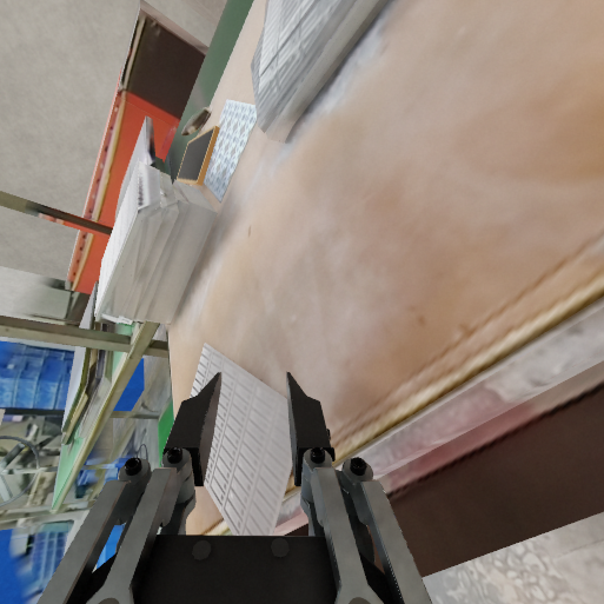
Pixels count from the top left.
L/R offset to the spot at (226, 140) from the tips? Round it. 5 cm left
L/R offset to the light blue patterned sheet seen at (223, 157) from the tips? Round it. 6 cm left
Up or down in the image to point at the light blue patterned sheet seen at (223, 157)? up
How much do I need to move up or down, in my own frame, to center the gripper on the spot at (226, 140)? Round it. 15 cm up
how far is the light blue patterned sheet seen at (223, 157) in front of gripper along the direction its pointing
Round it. 36 cm
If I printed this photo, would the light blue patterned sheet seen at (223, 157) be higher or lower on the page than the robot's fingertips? higher
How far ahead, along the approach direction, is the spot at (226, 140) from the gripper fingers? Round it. 37 cm
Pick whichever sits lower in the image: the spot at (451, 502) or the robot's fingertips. the spot at (451, 502)
